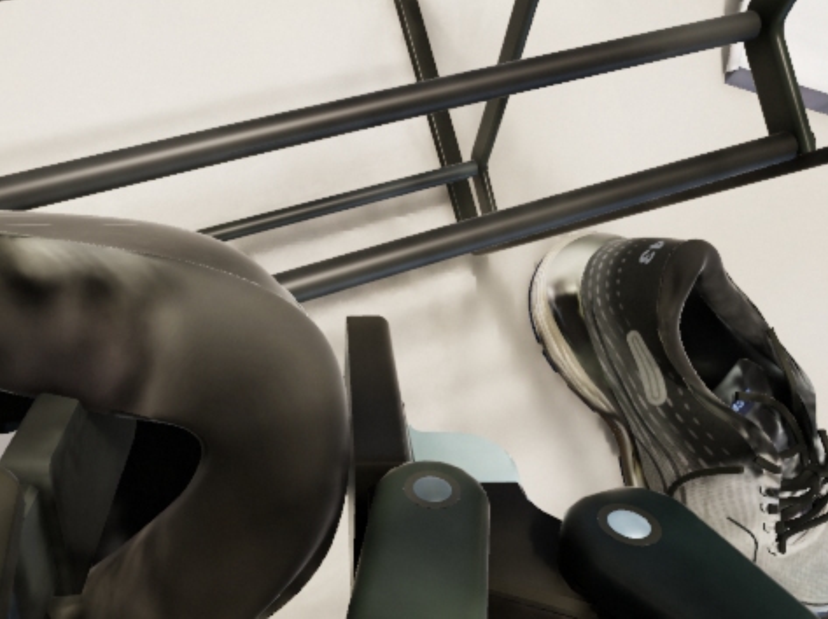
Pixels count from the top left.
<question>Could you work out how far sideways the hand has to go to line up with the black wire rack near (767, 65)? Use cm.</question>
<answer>15.6 to the right</answer>
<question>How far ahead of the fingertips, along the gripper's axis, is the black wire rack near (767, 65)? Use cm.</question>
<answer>15.2</answer>
